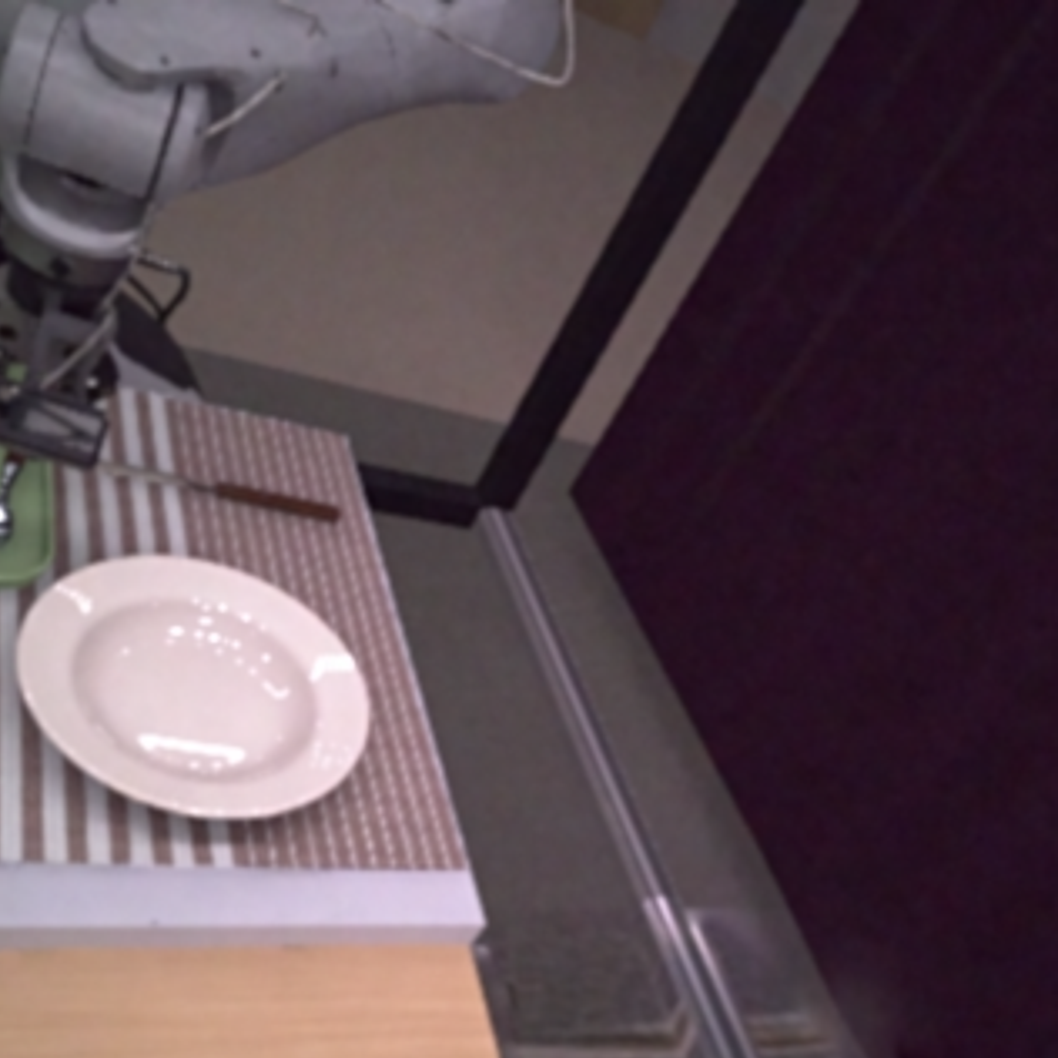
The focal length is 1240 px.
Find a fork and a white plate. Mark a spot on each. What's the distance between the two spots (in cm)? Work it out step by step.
Fork: pixel (5, 523), depth ≈ 82.0 cm
White plate: pixel (152, 634), depth ≈ 81.0 cm
Difference in the image plane ≈ 12.4 cm
Depth difference = 82.0 − 81.0 = 1.0 cm
Distance = √(difference in the image plane² + depth difference²) = √(12.4² + 1.0²) = 12.4 cm
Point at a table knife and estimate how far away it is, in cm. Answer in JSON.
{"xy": [252, 493], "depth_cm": 96.4}
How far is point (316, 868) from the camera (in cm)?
76.2
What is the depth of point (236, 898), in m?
0.720
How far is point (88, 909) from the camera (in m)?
0.672
